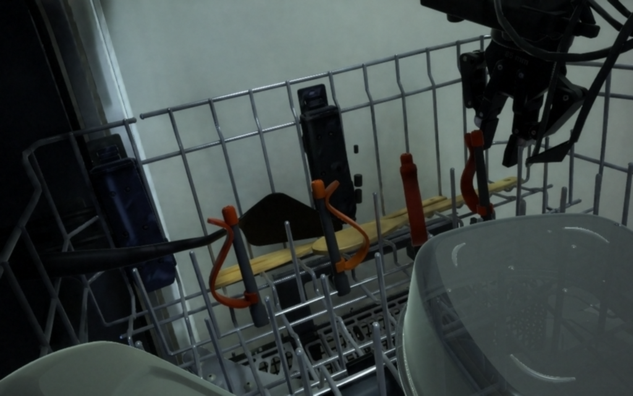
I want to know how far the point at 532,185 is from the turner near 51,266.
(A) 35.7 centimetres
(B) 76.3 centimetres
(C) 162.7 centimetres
B
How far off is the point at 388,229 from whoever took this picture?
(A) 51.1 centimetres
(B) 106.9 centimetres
A
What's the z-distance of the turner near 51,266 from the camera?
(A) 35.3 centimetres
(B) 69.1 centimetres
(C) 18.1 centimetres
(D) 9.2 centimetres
A
